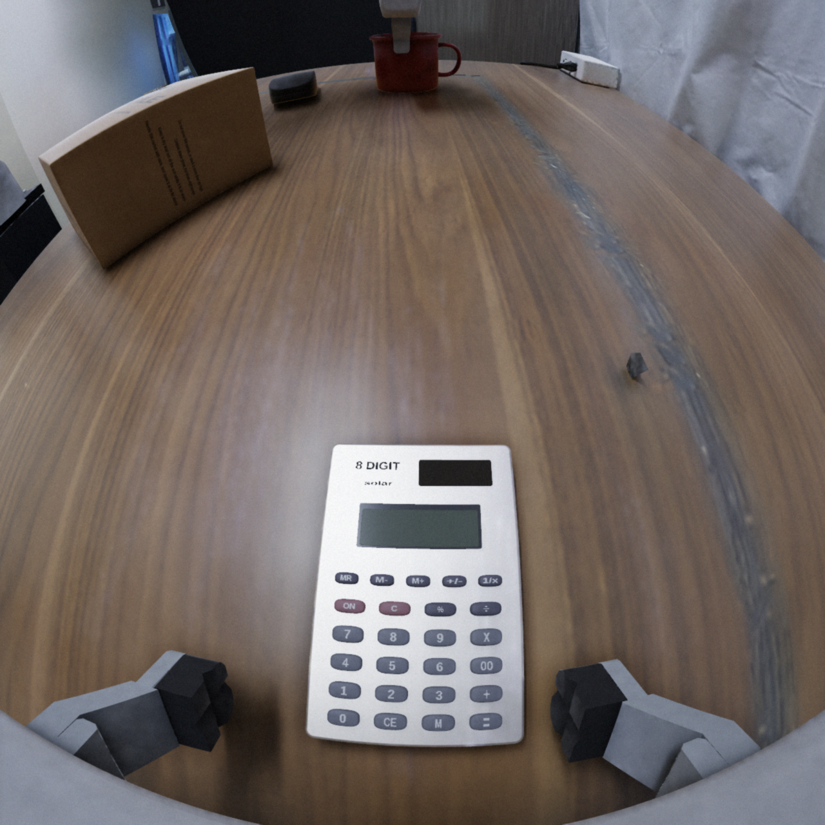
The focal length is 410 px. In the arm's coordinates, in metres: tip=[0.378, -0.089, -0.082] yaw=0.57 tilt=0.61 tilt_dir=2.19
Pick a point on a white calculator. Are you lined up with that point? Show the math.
White calculator: pixel (419, 539)
Going straight down, the gripper lands at: (390, 693)
Gap right in the picture ≈ 0.008 m
Gap up in the picture ≈ 0.042 m
Picture right, in the arm's axes = (cos(yaw), sin(yaw)) = (cos(0.57), sin(0.57)) = (0.842, 0.540)
Picture up, in the arm's axes = (-sin(yaw), cos(yaw)) = (-0.540, 0.842)
Move = gap right × picture right + gap up × picture up = 0.008 × (0.842, 0.540) + 0.042 × (-0.540, 0.842) = (-0.016, 0.040) m
New position = tip + move = (0.378, -0.089) + (-0.016, 0.040) = (0.362, -0.049) m
Length of the move = √((-0.016)² + 0.040²) = 0.043 m
Lined up (within 0.02 m)? 0.043 ≥ 0.02, so no
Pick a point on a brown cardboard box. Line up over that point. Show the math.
Brown cardboard box: pixel (171, 140)
Going straight down, the gripper lands at: (390, 693)
Gap right in the picture ≈ -0.154 m
Gap up in the picture ≈ 0.268 m
Picture right, in the arm's axes = (cos(yaw), sin(yaw)) = (cos(0.57), sin(0.57)) = (0.842, 0.540)
Picture up, in the arm's axes = (-sin(yaw), cos(yaw)) = (-0.540, 0.842)
Move = gap right × picture right + gap up × picture up = -0.154 × (0.842, 0.540) + 0.268 × (-0.540, 0.842) = (-0.274, 0.142) m
New position = tip + move = (0.378, -0.089) + (-0.274, 0.142) = (0.104, 0.053) m
Length of the move = √((-0.274)² + 0.142²) = 0.309 m
Already lined up (within 0.02 m)? 0.309 ≥ 0.02, so no
